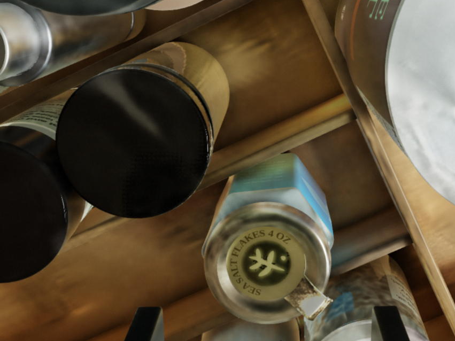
Which is closer, the spot at pixel x=2, y=323 or the spot at pixel x=90, y=59, to the gripper fingertips?
A: the spot at pixel x=2, y=323
B: the spot at pixel x=90, y=59
B
gripper to the spot at pixel x=59, y=309: go left or go right?
A: right
B: left
B
If we only count the gripper's forward direction, how far is the spot at pixel x=59, y=309 from the fingertips?
A: 18.3 centimeters
B: 12.2 centimeters
B
